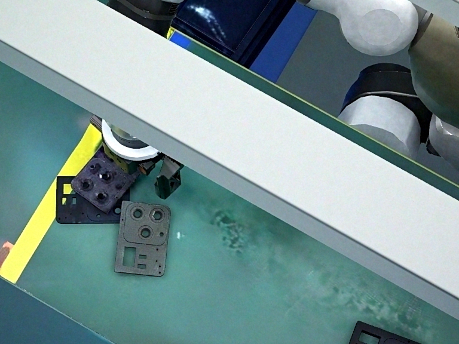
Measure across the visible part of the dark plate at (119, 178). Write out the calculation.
Real span ~ 5.1 cm
Edges: (87, 163), (123, 194)
Apparent span = sqrt((123 - 87)**2 + (194 - 163)**2) = 48 px
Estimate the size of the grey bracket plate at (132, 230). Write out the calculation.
Real span ~ 7.4 cm
Edges: (139, 274), (147, 203)
Apparent span = sqrt((147 - 139)**2 + (274 - 203)**2) = 71 px
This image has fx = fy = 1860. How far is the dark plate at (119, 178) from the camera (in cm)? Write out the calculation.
Depth = focal length * real span / apparent span = 1860 * 5.1 / 48 = 197.6 cm
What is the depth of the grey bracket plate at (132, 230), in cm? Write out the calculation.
Depth = focal length * real span / apparent span = 1860 * 7.4 / 71 = 193.9 cm
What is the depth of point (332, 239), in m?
0.84
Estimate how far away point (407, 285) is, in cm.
83.6
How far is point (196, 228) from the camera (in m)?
1.88
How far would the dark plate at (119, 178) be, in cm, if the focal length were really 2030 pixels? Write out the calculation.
Depth = focal length * real span / apparent span = 2030 * 5.1 / 48 = 215.7 cm
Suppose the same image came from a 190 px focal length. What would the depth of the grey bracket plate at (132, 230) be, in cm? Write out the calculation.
Depth = focal length * real span / apparent span = 190 * 7.4 / 71 = 19.8 cm
